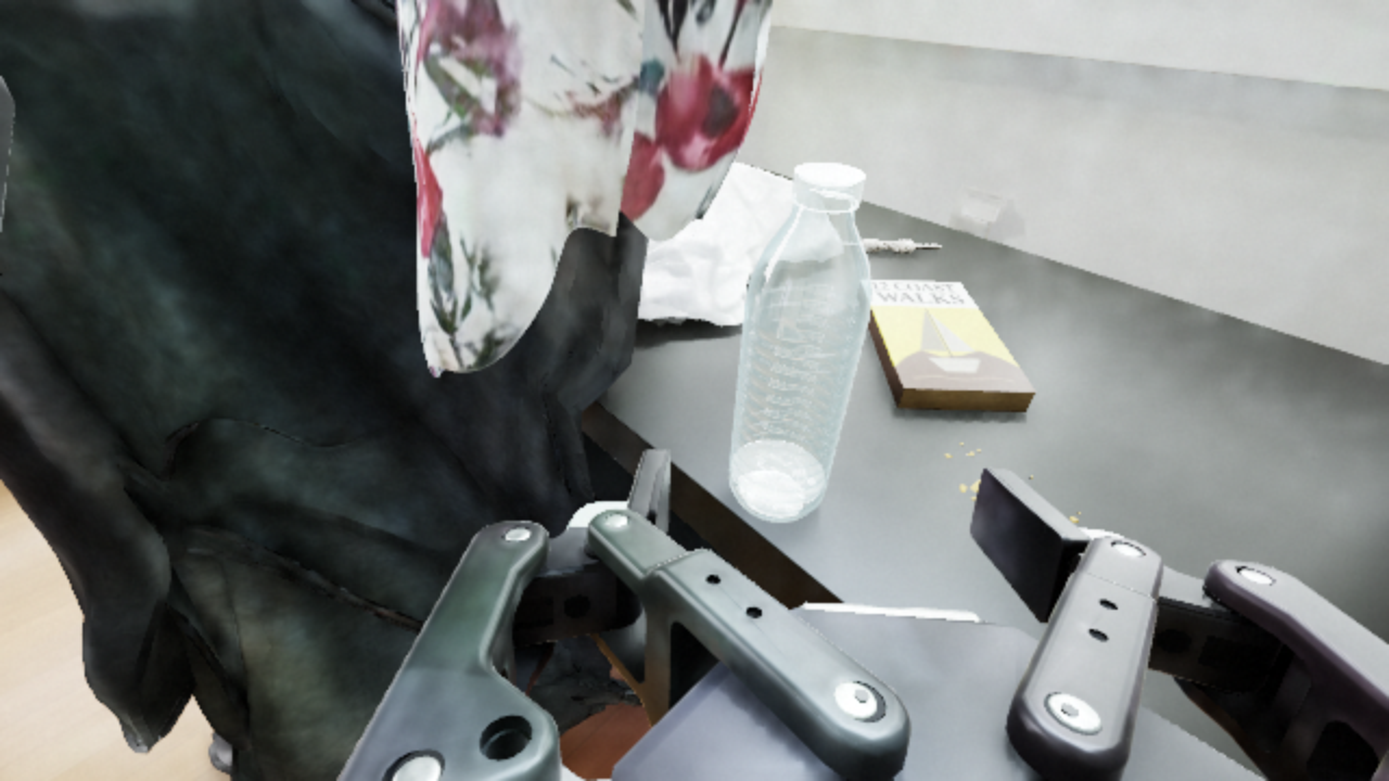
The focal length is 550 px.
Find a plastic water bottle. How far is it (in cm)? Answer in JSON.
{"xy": [808, 265], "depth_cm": 23.8}
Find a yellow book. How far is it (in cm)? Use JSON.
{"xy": [960, 348], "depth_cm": 46.4}
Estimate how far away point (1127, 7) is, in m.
0.746
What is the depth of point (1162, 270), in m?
0.901
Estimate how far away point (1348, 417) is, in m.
0.437
